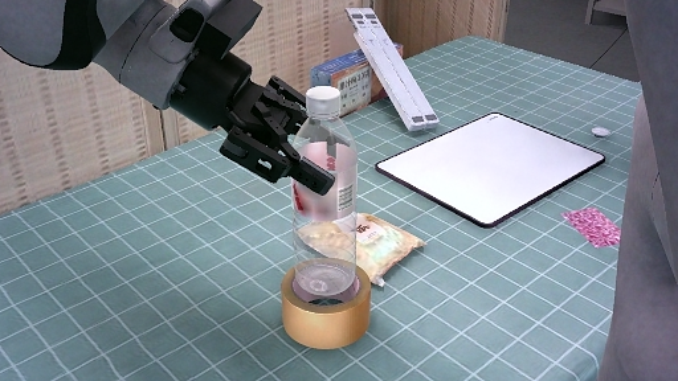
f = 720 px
Relative to the camera, the small whiteboard at (476, 169) sits at a depth of 108.7 centimetres.
Relative to the camera, the clear plastic bottle at (319, 263) sits at a depth of 72.1 centimetres.
Relative to the camera, the mottled pink strip at (607, 229) sits at a depth of 96.2 centimetres.
Relative to the camera, the long white slab at (395, 68) sits at a depth of 124.5 centimetres.
Relative to the camera, the spot at pixel (452, 49) sits at a depth of 155.5 centimetres.
Relative to the camera, the spot at pixel (595, 351) sits at a depth of 76.5 centimetres.
